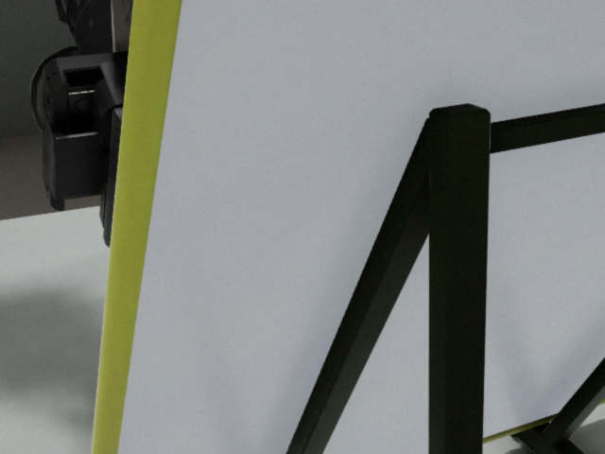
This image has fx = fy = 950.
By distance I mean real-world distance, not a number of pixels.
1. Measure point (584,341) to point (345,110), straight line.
The distance is about 22.0 cm.
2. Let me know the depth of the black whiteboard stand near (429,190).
21.4 cm from the camera.
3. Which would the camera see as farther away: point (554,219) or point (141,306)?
It would be point (554,219).
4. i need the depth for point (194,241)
It's about 21.6 cm away.
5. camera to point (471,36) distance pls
It's roughly 19.8 cm from the lens.
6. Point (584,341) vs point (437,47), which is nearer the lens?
Point (437,47), it seems.
